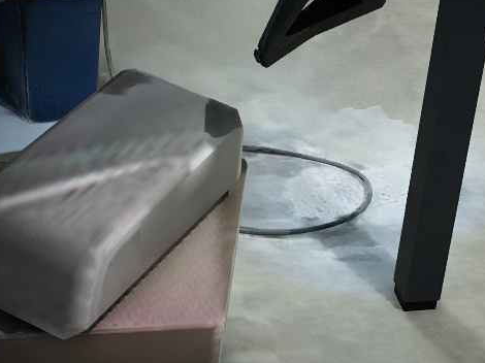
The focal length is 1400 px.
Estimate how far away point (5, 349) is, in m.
0.620
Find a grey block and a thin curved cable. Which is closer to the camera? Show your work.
Grey block: at (62, 242), depth ≈ 59.8 cm
Thin curved cable: at (321, 161), depth ≈ 238.1 cm
Depths: 59.8 < 238.1
Closer: grey block
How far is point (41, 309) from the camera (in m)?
0.607
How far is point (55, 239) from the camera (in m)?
0.599
